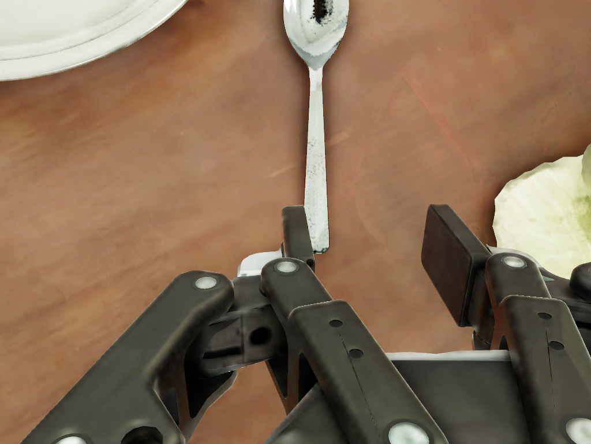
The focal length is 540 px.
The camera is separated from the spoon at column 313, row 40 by 24.8 cm.
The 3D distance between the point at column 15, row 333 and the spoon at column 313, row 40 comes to 17.9 cm.
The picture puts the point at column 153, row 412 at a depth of 8.5 cm.
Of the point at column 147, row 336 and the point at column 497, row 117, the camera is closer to the point at column 147, row 336.
